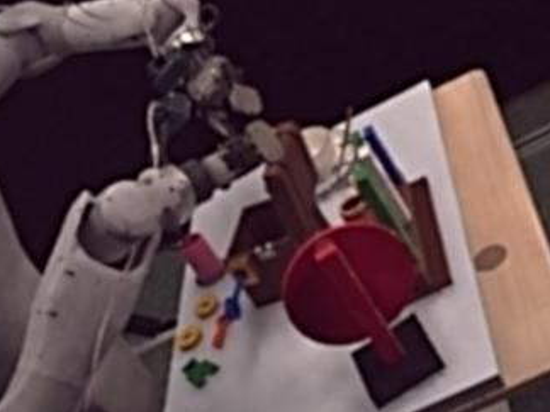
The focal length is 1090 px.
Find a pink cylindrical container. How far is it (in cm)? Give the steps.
Position in the image: (199, 260)
Edge pixels: (189, 234), (217, 283)
Apparent span = √((217 − 189)² + (283 − 234)²) = 56 px
True span ≈ 9.4 cm
Distance = focal length × true span ÷ apparent span = 1090 × 9.4 ÷ 56 = 183.0 cm
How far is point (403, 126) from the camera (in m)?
1.93
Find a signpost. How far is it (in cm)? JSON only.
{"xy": [389, 360], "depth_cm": 136.8}
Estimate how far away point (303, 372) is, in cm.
148.8
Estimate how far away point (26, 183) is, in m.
3.26
